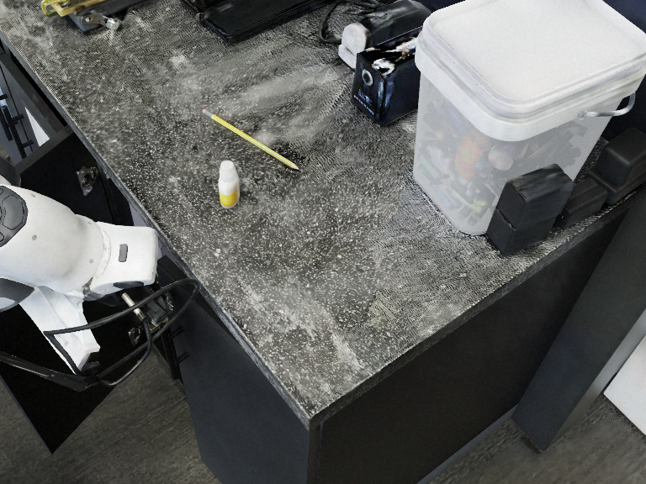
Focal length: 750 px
Operator: Is it the case that the spot at column 415, row 435 is closer to the camera than the black block seen at column 633, row 167? (Y/N)
Robot: N
Operator: The white bottle seen at column 233, row 191 from the spot at column 146, row 378, distance? No need to be exact. Reply in plain English.
Robot: Somewhere around 95 centimetres.
Operator: From where this photo was taken, how far away is the white bottle seen at column 233, row 191? No need to be exact. Reply in plain English.
Robot: Around 100 centimetres.
